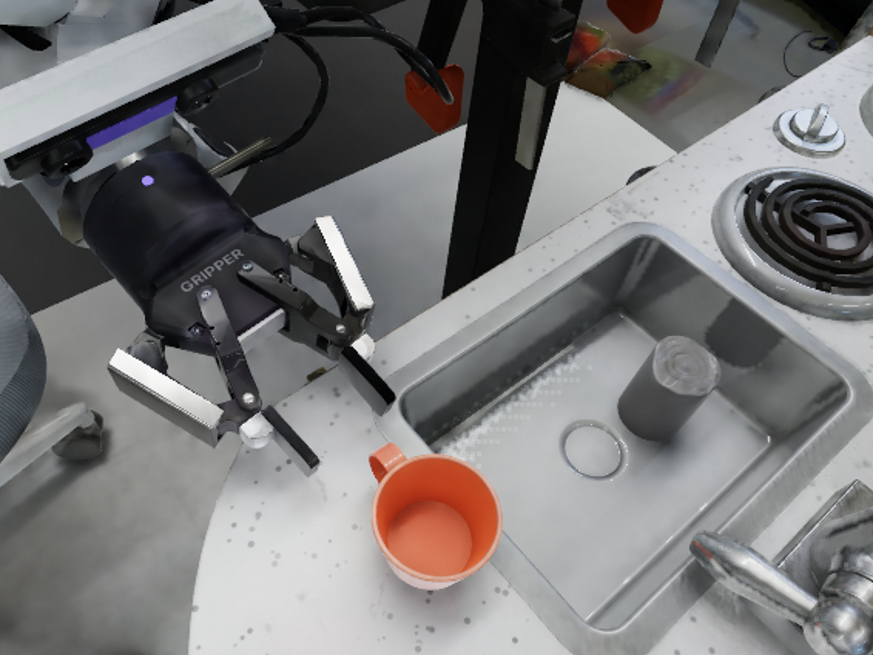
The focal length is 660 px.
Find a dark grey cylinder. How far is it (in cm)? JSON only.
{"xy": [665, 398], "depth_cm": 39.7}
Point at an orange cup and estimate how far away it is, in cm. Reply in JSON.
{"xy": [448, 537], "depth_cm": 32.3}
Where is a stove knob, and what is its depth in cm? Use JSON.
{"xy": [821, 125], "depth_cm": 49.4}
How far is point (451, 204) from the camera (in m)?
1.254
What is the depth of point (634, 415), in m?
0.428
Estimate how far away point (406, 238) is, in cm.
120.0
